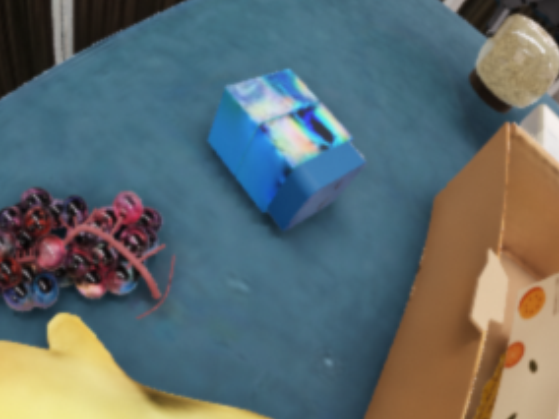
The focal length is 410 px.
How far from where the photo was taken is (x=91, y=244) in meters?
0.23

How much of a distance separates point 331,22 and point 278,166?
0.30 m

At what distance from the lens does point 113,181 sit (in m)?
0.27

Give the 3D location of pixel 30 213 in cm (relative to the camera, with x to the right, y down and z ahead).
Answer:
(-14.6, 0.3, 21.1)

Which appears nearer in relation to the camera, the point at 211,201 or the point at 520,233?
the point at 211,201

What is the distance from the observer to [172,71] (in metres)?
0.34

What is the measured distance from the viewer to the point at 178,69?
34.4 centimetres

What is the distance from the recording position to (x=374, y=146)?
381mm

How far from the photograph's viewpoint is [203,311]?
0.25m

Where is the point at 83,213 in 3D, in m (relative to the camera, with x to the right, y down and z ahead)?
(-0.122, 0.003, 0.236)

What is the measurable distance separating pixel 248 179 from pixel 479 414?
0.833 feet

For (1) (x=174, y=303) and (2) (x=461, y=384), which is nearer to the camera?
(2) (x=461, y=384)

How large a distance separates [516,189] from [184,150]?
28.3 centimetres

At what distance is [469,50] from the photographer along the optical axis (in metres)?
0.58

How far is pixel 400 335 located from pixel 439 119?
27.5 cm

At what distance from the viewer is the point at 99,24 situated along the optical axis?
74.5 centimetres

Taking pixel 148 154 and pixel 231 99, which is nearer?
pixel 231 99
